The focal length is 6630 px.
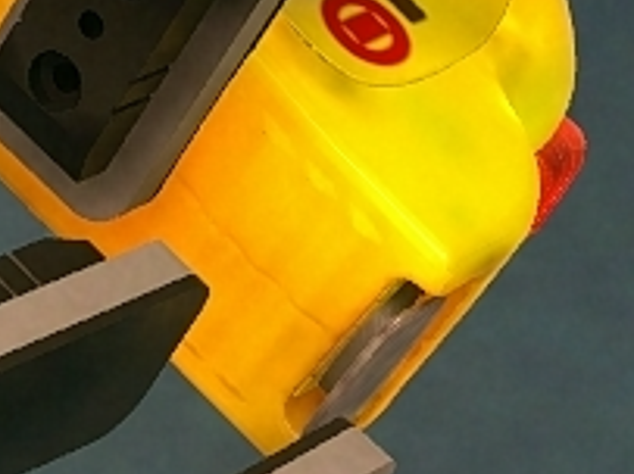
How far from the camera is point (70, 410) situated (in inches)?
25.21

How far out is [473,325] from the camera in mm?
870

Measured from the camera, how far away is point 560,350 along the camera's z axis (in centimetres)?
86.9

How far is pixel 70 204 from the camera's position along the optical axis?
0.672 metres

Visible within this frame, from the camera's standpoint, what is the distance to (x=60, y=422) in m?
0.641

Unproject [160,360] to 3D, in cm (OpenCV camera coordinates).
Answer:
(-1.5, 1.2, 65.0)

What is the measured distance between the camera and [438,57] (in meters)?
0.676

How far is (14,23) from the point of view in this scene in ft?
2.196

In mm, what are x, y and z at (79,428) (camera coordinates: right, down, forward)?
(-23, 19, 647)

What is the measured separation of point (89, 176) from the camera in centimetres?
66.5

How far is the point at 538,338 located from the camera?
87.0cm

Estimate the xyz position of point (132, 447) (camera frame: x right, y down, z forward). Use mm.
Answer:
(-24, 28, 865)
